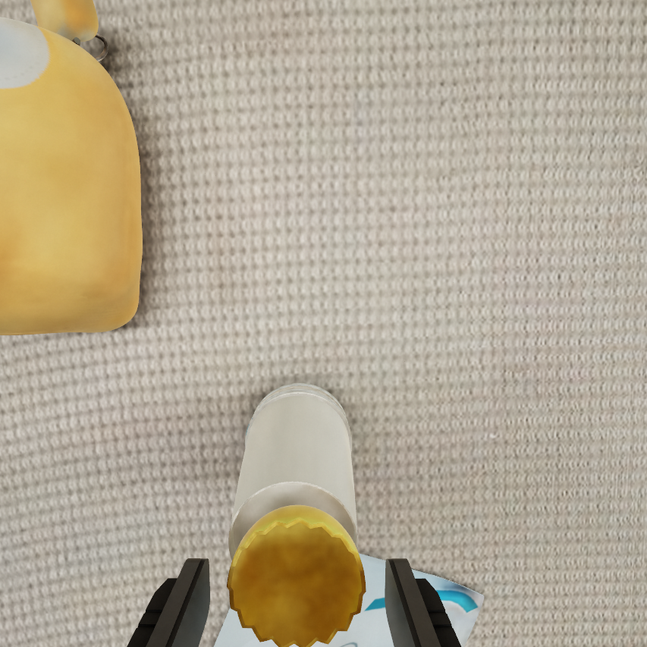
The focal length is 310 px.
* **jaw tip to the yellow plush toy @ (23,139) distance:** 20.3 cm
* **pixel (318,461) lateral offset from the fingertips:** 0.9 cm to the right
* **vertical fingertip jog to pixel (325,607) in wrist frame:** 1.8 cm down
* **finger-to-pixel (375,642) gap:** 21.1 cm
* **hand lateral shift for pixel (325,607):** 1.0 cm to the right
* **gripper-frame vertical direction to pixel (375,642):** down
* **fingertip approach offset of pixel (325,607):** 0.8 cm
